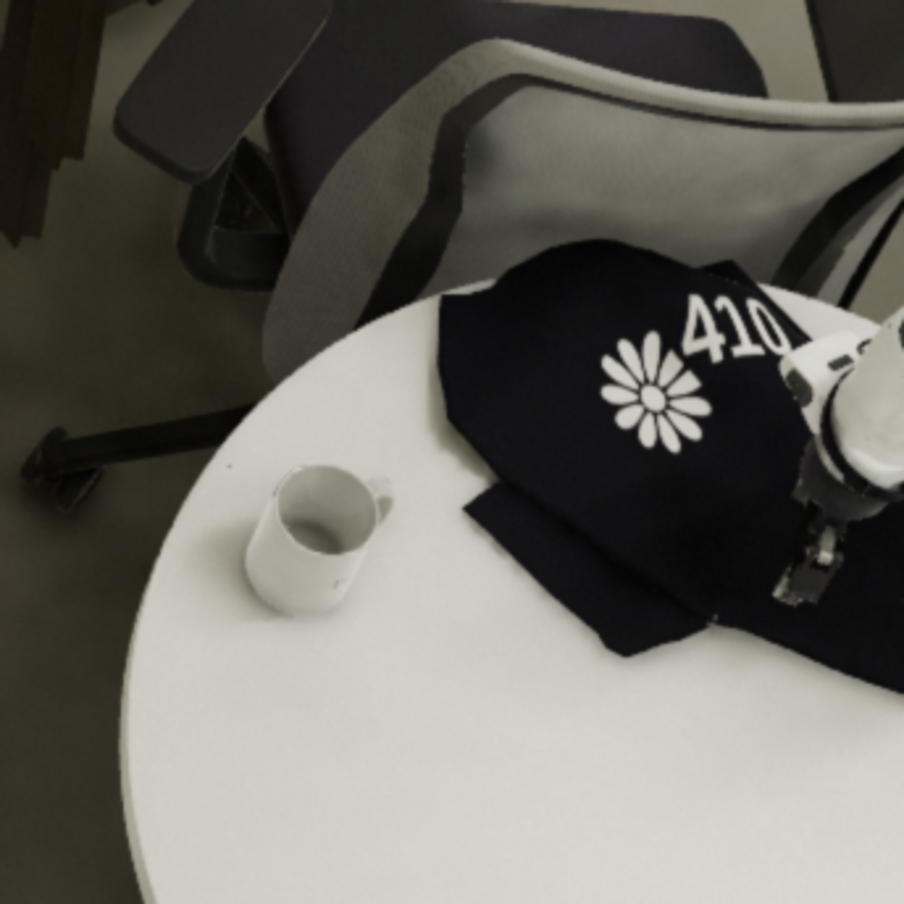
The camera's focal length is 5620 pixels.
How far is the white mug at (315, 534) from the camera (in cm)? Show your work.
Actual size ≈ 12.0 cm
Opposite edges: (279, 609), (348, 470)
Size in pixels = √((348 - 279)² + (609 - 470)²) = 155 px
Distance = focal length · actual size / size in pixels = 5620 · 12.0 / 155 = 435.1 cm
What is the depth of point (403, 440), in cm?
436.7
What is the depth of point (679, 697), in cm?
433.0
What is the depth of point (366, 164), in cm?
446.4
